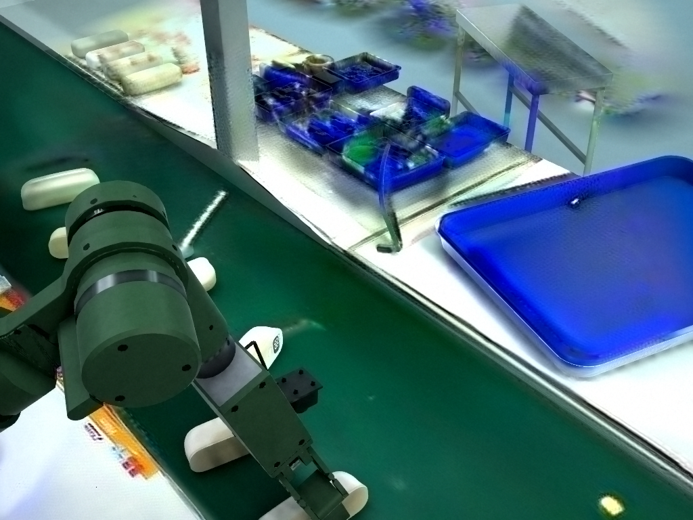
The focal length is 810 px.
please estimate depth for the empty blue box at (479, 131)
The camera sees the empty blue box at (479, 131) at a depth of 4.4 ft.

Depth comparison between the blue tray at (580, 261) and point (349, 405): which is farther?
Of the two, the blue tray at (580, 261) and point (349, 405), the farther is the blue tray at (580, 261).

Tell me the distance from the camera to point (290, 300).
The distance from the camera to point (290, 300) is 3.2 ft.

What is the depth value of point (270, 123)?
In this image, the depth of point (270, 123) is roughly 4.5 ft.

Work out how far point (486, 176) is from the camera's viewpoint.
Point (486, 176) lies at roughly 4.0 ft from the camera.

Is point (226, 453) out past 3.3 ft from the camera?
No

